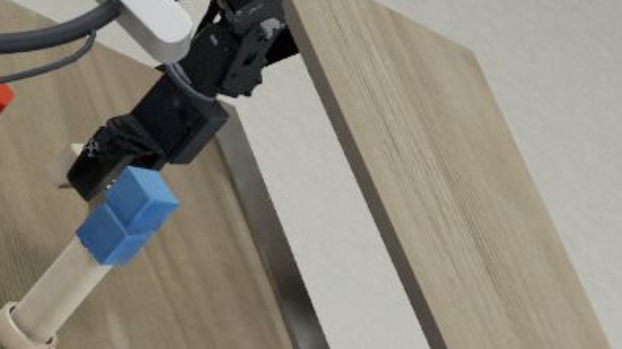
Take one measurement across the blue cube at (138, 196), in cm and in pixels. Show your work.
Real size: about 4.2 cm
Edges: (116, 177), (165, 220)
Size in the image = sqrt((165 - 116)^2 + (220 - 177)^2) = 65 px
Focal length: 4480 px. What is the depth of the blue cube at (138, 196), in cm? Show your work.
Depth = focal length * real size / size in the image = 4480 * 4.2 / 65 = 289.5 cm
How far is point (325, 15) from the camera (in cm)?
332.9
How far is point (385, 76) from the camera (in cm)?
332.0
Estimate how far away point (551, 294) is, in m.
3.23
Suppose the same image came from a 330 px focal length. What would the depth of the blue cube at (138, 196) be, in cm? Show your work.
Depth = focal length * real size / size in the image = 330 * 4.2 / 65 = 21.3 cm
